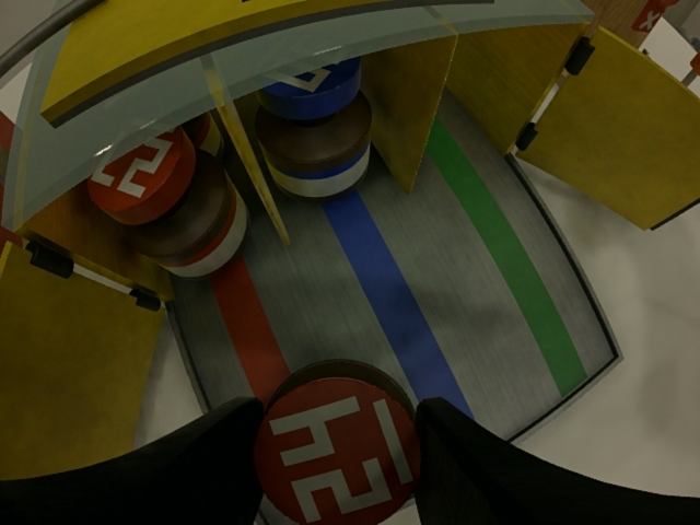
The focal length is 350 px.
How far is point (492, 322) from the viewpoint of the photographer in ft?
0.408

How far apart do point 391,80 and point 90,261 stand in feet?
0.348

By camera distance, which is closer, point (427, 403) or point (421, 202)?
point (427, 403)

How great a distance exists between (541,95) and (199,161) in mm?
125

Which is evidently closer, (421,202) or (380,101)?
(380,101)

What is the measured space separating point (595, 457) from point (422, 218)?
13.6cm

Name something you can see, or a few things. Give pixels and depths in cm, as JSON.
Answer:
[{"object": "red-topped cylinder", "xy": [345, 435], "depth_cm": 6.0}, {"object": "red octagonal ring", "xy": [651, 14], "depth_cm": 9.8}]

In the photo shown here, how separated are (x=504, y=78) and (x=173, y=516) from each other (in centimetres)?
16.1

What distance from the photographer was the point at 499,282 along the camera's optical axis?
0.129 metres

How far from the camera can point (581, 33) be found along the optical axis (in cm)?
7.4

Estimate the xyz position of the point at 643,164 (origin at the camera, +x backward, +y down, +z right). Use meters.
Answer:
(-0.101, -0.039, 0.118)

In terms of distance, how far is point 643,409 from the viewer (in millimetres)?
116

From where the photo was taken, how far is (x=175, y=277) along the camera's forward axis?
130 mm

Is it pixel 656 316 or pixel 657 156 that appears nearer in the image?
pixel 657 156

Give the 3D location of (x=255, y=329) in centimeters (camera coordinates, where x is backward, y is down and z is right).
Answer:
(-12.4, 2.5, -3.5)

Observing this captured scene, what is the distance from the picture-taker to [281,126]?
4.27 inches

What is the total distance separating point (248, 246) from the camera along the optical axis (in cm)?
13.4

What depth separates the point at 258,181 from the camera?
0.085 meters
